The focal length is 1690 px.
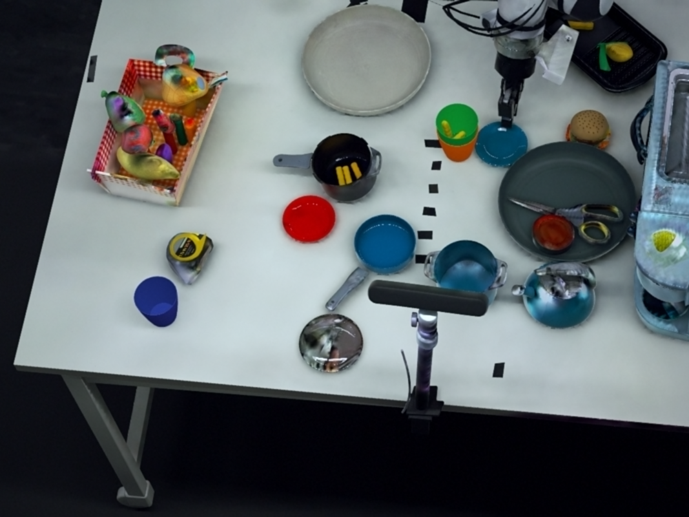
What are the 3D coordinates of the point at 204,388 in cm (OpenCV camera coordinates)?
(-25.4, 23.6, 306.9)

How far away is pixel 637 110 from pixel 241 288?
82.1 centimetres

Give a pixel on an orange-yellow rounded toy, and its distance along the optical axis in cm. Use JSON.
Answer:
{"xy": [177, 94], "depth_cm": 315.7}

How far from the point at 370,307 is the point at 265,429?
0.821m

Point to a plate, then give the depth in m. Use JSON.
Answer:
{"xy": [350, 40], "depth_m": 3.322}

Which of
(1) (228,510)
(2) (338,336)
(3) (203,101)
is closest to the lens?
(2) (338,336)

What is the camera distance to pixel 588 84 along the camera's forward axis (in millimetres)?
3236

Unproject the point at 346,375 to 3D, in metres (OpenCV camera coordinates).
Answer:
(0.003, 0.207, 2.992)

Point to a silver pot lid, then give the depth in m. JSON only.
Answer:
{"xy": [318, 349], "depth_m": 3.008}

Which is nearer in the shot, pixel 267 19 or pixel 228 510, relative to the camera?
pixel 267 19

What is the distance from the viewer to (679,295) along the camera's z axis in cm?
282.5

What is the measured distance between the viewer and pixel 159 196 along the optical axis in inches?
123.25

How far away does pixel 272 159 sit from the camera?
10.544ft

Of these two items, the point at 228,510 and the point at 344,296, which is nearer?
the point at 344,296

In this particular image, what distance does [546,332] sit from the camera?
3000 millimetres

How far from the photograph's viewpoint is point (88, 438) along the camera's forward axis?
12.496 ft

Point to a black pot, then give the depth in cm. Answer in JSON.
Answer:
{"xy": [325, 165], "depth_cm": 318.2}

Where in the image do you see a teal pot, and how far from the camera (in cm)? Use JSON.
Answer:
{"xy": [447, 271], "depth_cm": 307.1}

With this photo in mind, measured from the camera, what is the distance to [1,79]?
14.076 ft

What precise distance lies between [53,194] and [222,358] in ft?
4.072

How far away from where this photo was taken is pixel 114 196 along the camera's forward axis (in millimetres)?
3204

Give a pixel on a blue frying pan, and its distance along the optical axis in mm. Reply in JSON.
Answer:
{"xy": [397, 243], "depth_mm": 3097}

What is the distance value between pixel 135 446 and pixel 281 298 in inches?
26.28
